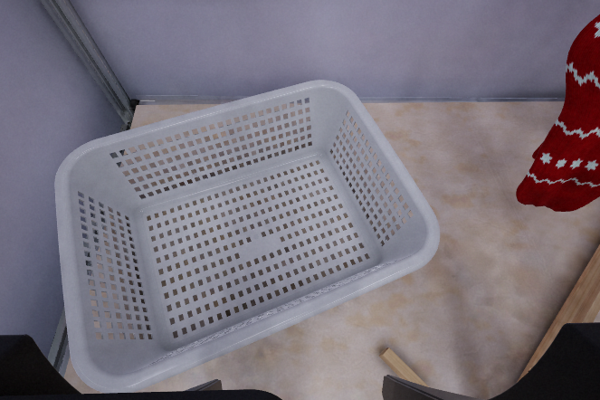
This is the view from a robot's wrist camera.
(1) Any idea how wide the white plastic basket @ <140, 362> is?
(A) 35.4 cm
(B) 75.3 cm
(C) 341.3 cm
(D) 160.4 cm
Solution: A
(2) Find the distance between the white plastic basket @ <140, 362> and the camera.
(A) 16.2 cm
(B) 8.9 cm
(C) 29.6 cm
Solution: C
